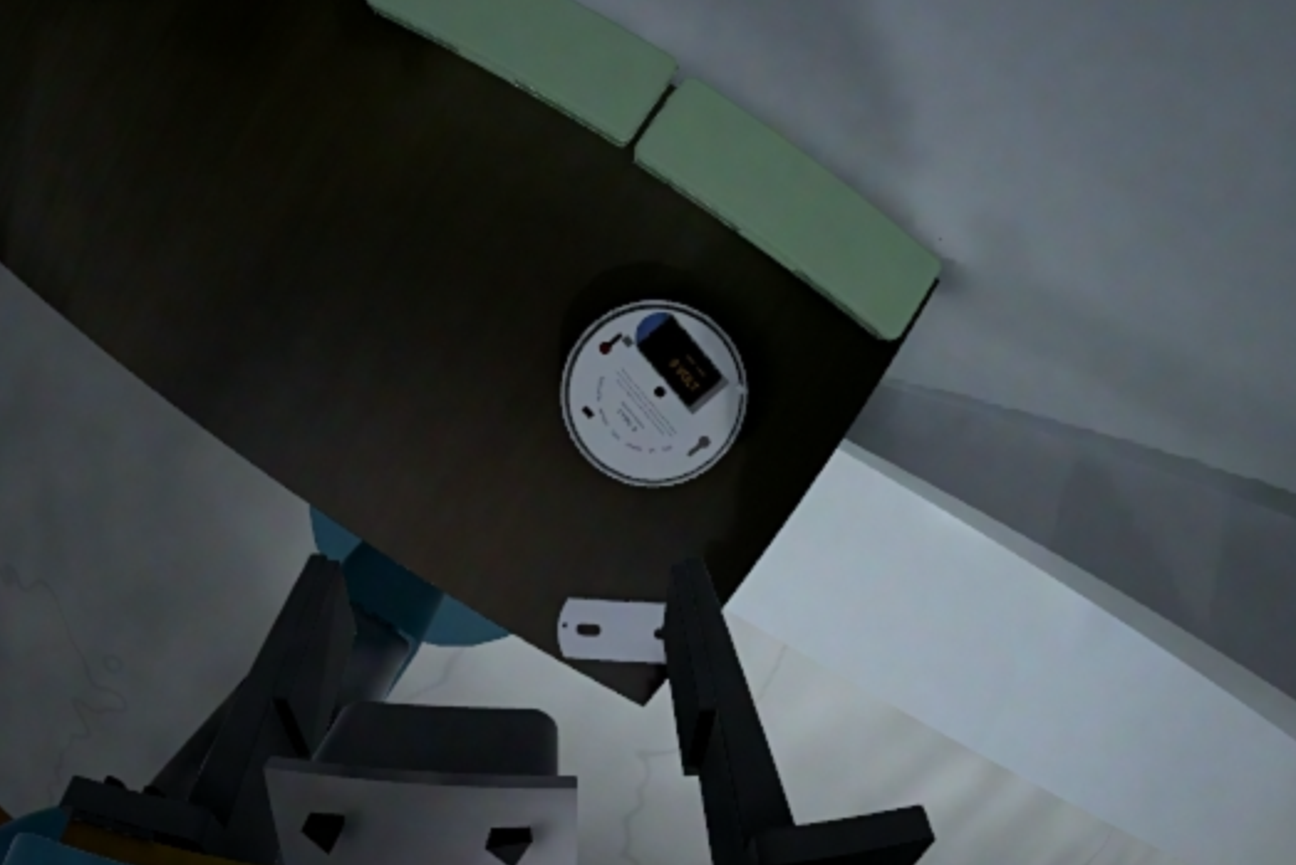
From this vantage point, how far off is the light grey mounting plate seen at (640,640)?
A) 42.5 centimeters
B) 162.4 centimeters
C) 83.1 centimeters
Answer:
A)
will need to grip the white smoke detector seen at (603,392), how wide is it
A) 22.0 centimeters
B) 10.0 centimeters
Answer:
B)
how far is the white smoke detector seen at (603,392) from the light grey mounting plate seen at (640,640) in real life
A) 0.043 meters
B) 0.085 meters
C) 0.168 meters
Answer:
C)
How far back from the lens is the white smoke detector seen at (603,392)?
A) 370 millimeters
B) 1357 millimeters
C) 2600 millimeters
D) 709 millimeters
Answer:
A)
